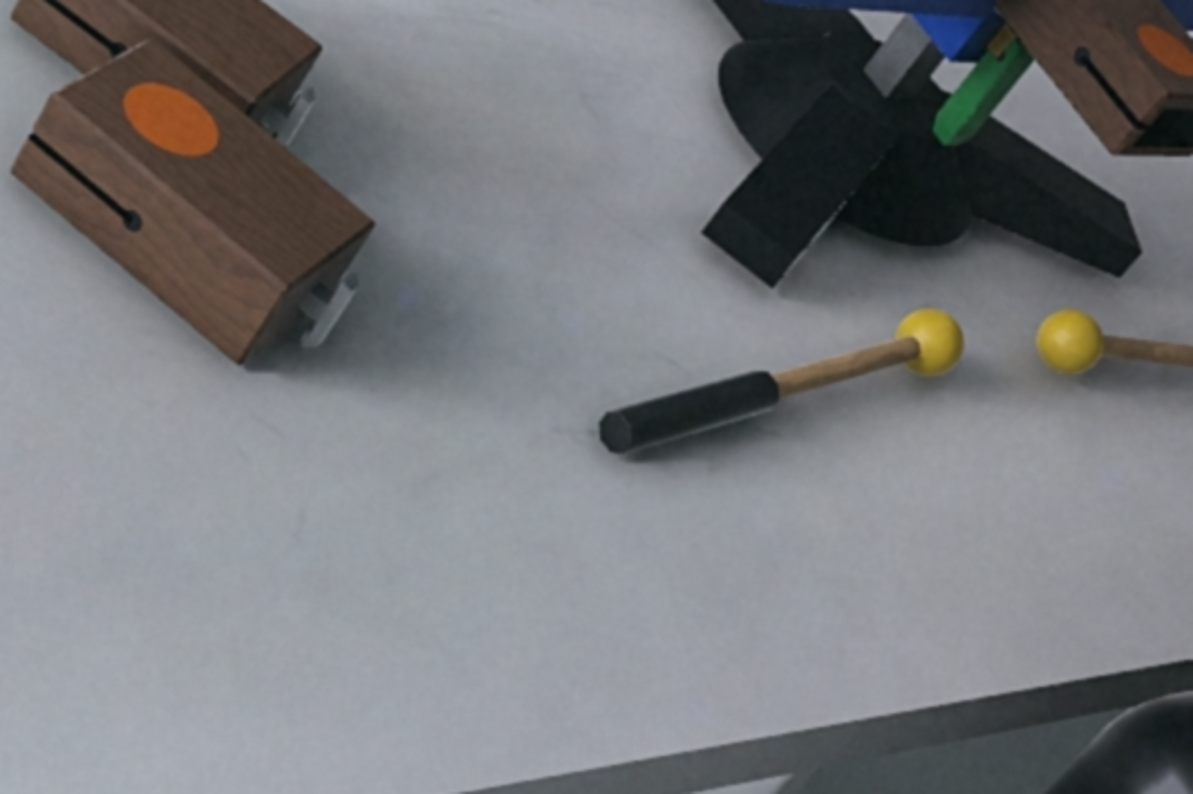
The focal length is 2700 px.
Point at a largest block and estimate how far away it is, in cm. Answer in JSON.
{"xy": [115, 146], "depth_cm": 78.5}
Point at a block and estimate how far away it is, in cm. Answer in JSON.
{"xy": [1122, 23], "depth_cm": 93.9}
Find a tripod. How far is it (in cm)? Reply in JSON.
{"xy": [862, 119], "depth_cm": 101.0}
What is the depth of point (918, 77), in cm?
102.9
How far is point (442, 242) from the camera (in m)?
0.89
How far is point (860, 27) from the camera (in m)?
1.07
